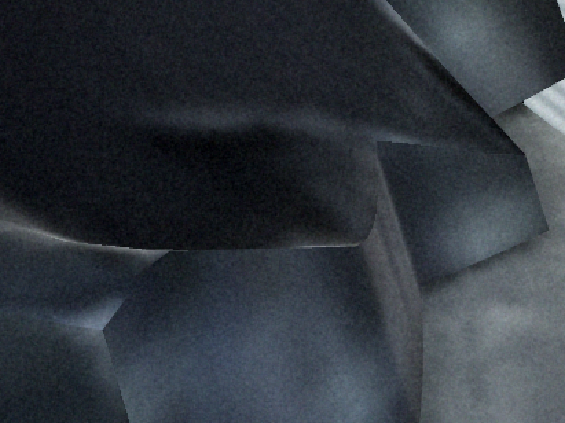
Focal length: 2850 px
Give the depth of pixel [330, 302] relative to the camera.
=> Pixel [330, 302] sits about 453 millimetres away.
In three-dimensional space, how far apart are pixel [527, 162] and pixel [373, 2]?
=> Roughly 41 millimetres.
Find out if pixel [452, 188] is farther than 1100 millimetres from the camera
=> no
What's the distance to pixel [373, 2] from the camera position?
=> The camera is 516 millimetres from pixel [373, 2].
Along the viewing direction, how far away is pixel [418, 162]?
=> About 495 millimetres.
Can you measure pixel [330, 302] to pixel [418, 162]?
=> About 51 millimetres.
